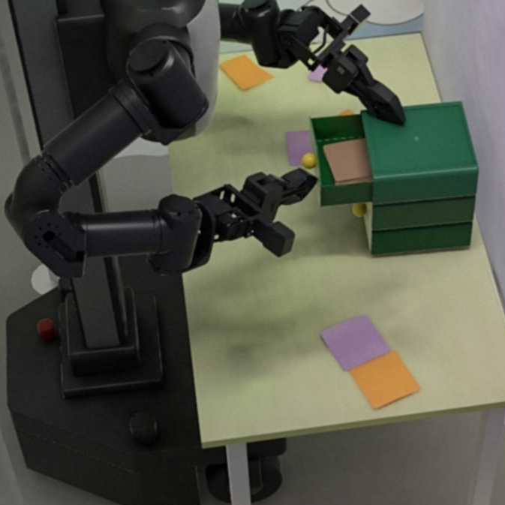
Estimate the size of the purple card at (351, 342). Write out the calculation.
Real span ~ 9.9 cm
Edges: (331, 352), (378, 331)
Span in pixels = sqrt((378 - 331)**2 + (352 - 331)**2) = 51 px
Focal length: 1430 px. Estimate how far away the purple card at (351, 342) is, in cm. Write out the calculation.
Distance from the camera = focal length * real span / span in pixels = 1430 * 9.9 / 51 = 277.6 cm
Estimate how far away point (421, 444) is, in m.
3.380
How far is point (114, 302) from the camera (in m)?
2.967
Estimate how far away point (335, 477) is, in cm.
333.0
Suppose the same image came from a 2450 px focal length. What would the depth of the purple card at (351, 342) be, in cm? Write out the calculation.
Distance from the camera = focal length * real span / span in pixels = 2450 * 9.9 / 51 = 475.6 cm
